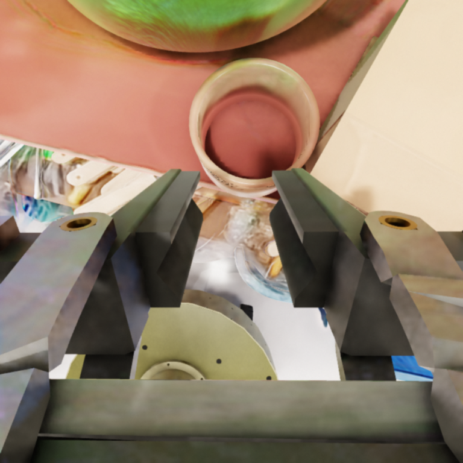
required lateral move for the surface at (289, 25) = Right
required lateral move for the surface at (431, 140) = Right
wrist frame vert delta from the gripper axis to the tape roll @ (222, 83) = Up 4.6cm
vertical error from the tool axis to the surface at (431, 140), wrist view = Up 1.9cm
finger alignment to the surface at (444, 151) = Right 9.8cm; up 1.4cm
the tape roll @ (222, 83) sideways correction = Left 1.0cm
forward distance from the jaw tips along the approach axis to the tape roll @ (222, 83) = 10.2cm
